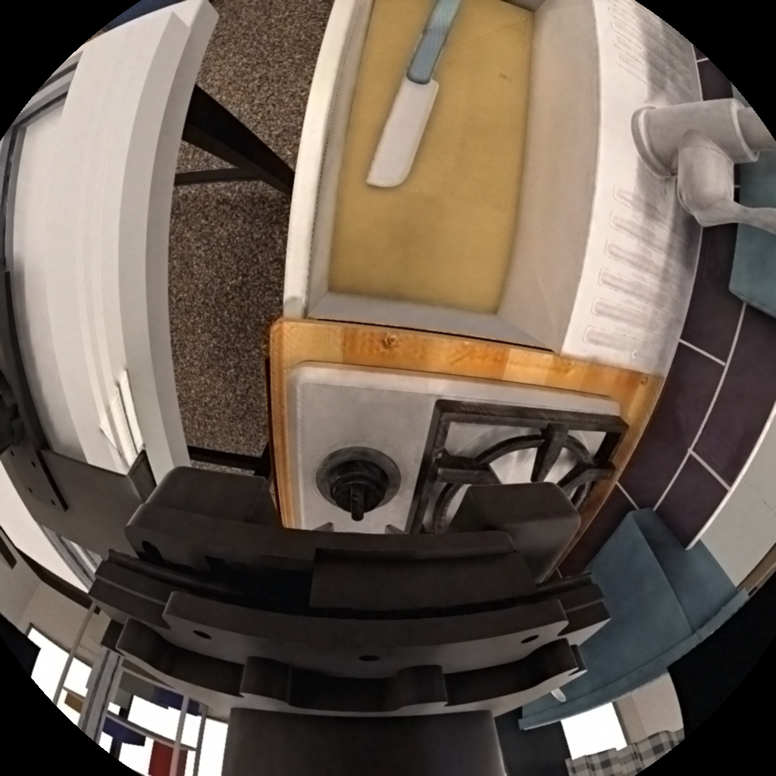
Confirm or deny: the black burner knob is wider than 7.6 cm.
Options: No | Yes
No
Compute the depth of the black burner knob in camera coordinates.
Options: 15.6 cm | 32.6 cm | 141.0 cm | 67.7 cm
15.6 cm
